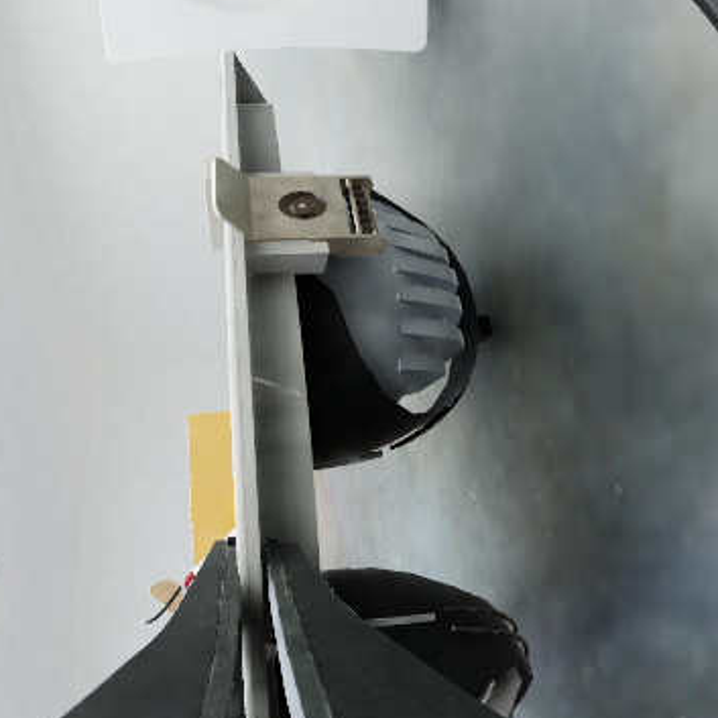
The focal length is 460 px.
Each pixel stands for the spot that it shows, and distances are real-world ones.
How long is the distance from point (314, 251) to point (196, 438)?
84.9cm

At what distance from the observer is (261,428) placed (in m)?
0.091

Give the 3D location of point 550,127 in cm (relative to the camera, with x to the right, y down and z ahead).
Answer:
(6.1, -6.6, 12.0)

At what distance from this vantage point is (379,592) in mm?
116

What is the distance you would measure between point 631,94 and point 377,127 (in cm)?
18.8

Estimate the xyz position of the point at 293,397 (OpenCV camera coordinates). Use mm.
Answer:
(-13, 8, 94)

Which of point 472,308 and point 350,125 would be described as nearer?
point 472,308

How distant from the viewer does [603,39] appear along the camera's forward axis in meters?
0.089

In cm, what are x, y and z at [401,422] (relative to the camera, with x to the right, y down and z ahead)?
(1.3, 1.8, 13.6)

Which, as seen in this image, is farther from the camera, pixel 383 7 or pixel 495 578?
pixel 495 578

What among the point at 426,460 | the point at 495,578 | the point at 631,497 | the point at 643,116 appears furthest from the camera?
the point at 426,460

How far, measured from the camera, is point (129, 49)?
14.2 cm

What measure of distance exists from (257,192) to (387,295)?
4.5 cm

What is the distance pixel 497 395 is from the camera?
176mm

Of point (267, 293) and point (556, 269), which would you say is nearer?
point (267, 293)

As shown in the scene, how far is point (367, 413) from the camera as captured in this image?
12.6 cm

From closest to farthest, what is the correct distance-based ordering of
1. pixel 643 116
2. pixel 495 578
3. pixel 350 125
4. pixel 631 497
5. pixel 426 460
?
pixel 643 116 < pixel 631 497 < pixel 495 578 < pixel 426 460 < pixel 350 125

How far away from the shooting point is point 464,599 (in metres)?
0.123

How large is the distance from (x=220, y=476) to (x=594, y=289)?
81.2 cm

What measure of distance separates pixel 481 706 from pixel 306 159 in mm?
487

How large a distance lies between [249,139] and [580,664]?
19.4cm

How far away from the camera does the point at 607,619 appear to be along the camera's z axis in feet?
0.371

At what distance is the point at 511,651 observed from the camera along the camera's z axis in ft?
0.358
